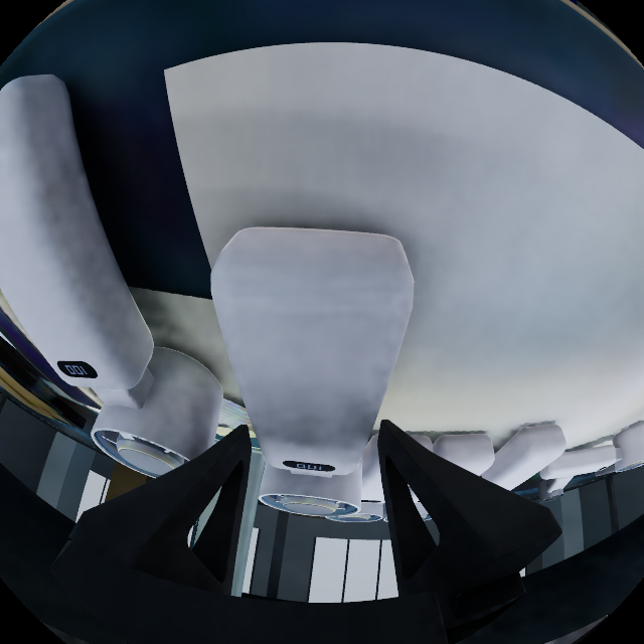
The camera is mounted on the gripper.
Input: Where along the depth axis is pixel (x=535, y=401), counting from the camera? Answer in mm.
Output: 125
Input: Tell me the distance from the viewpoint to pixel (x=525, y=424). Answer in mm.
Output: 151
Input: Depth to pixel (x=505, y=455), please. Answer in mm.
Output: 163
